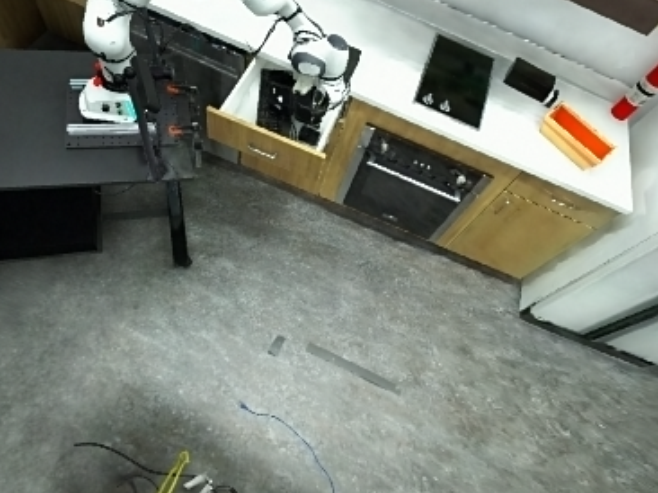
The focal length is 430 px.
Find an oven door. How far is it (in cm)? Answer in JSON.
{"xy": [382, 180], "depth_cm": 204.2}
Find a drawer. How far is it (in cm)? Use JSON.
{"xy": [536, 186], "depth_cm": 180.4}
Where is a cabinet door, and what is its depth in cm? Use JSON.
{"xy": [529, 225], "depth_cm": 201.3}
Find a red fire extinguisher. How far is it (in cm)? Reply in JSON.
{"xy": [626, 101], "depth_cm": 192.2}
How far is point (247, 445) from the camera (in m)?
1.810
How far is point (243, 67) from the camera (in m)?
1.765
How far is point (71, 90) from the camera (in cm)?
151.1
